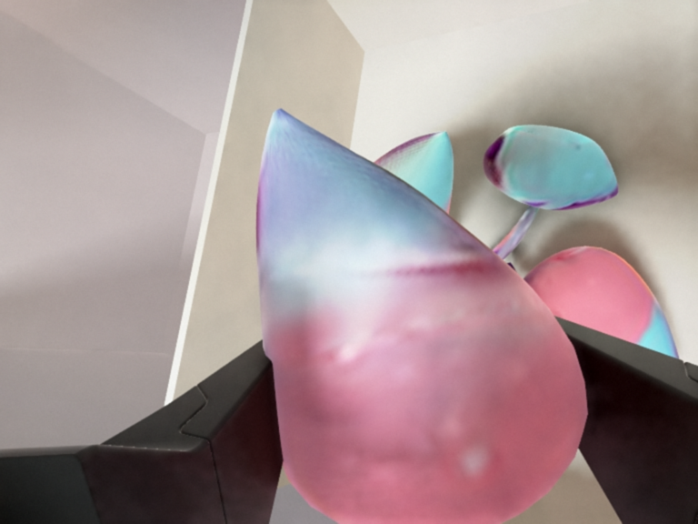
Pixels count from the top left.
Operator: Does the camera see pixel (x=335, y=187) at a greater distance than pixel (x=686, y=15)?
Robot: no
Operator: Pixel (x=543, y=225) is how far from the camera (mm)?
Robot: approximately 307mm
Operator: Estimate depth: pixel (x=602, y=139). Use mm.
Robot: approximately 300mm
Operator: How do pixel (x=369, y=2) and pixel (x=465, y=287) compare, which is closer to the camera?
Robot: pixel (x=465, y=287)
